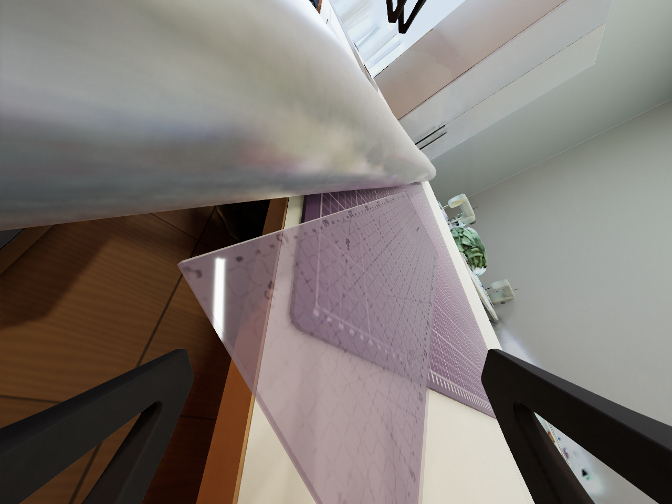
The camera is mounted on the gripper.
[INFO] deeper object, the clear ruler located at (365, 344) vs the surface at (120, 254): surface at (120, 254)
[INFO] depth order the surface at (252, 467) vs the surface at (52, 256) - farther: surface at (52, 256)
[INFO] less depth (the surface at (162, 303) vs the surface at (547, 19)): surface at (162, 303)
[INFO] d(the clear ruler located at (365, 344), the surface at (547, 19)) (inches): 72.1
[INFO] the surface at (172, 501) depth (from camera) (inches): 25.8
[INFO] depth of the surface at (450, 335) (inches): 12.7
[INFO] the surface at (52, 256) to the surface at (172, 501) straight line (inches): 28.7
